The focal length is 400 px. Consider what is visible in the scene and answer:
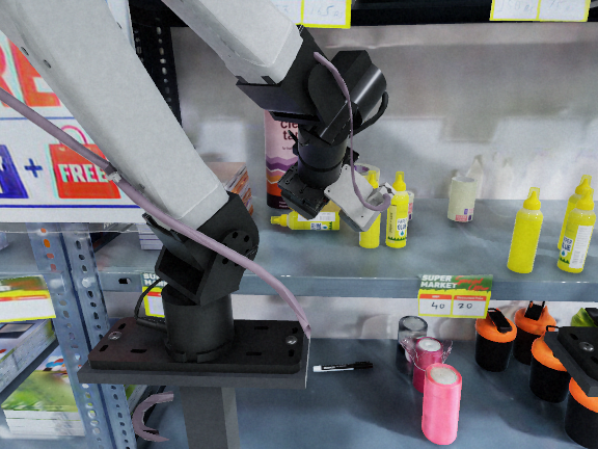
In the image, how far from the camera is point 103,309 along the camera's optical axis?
0.60 metres

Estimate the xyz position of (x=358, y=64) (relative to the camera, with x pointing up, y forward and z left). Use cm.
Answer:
(17.6, 43.4, -6.6)

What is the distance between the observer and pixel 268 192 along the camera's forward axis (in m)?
0.83

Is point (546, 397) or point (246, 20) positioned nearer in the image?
point (246, 20)

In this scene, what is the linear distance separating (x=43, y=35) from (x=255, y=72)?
0.16m

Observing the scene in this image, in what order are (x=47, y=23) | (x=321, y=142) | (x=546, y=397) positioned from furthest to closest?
1. (x=546, y=397)
2. (x=321, y=142)
3. (x=47, y=23)

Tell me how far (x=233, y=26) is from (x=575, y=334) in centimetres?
43.1

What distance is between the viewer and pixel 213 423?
410 mm

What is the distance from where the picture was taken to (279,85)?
0.35 metres

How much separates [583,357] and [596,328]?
0.193ft

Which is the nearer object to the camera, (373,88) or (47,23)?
(47,23)

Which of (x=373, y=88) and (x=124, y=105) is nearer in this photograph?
(x=124, y=105)

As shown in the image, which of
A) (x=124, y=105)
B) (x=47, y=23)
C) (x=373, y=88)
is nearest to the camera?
(x=47, y=23)

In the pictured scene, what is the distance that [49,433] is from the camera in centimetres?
78.6

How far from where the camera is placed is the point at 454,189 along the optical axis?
0.72 m

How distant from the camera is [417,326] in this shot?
881 mm

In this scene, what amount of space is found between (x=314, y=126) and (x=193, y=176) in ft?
0.52

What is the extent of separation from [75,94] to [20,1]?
0.05m

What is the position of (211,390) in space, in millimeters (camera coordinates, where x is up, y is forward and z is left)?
(-163, 394, 85)

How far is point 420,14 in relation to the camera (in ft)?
2.48

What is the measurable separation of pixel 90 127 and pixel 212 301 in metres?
0.17

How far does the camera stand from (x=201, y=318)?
13.99 inches

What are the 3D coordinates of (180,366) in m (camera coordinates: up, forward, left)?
(-0.130, 0.368, 0.108)
